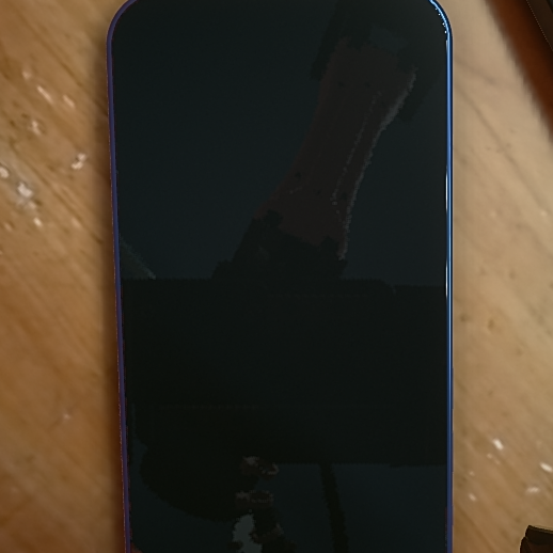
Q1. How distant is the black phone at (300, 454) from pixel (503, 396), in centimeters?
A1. roughly 4.9 cm

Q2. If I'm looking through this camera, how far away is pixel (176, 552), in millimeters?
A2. roughly 152 mm

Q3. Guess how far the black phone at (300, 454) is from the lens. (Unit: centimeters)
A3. roughly 15.0 cm

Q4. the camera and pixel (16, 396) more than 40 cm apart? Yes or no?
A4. no

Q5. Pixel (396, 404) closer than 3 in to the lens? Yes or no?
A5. no

